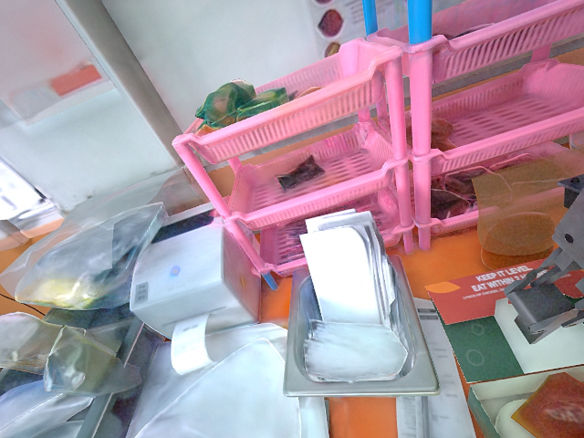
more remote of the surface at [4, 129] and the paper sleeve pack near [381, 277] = surface at [4, 129]
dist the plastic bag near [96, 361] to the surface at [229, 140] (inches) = 13.3
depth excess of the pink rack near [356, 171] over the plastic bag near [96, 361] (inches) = 5.5
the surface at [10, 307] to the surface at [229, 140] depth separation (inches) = 23.0
